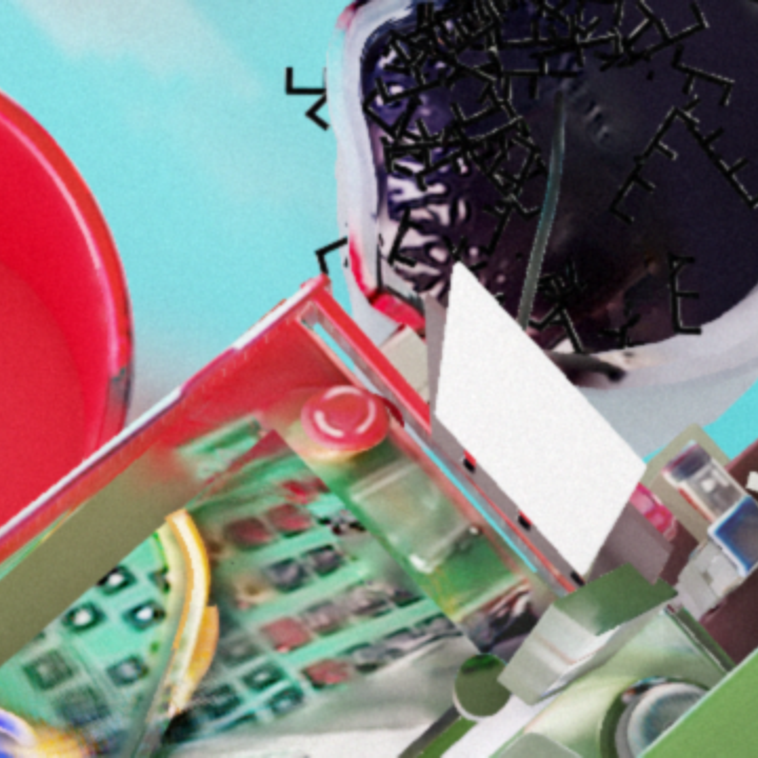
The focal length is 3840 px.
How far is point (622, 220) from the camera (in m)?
2.176
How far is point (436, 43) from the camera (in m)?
2.197
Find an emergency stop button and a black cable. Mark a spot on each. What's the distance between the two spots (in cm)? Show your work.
Emergency stop button: at (337, 405), depth ≈ 190.5 cm
Black cable: at (756, 483), depth ≈ 186.1 cm
Gap across the image ≈ 20.6 cm
Depth gap = 190.5 − 186.1 = 4.4 cm
Total distance = √(gap across the image² + depth gap²) = √(20.6² + 4.4²) = 21.1 cm
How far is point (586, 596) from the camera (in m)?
1.306
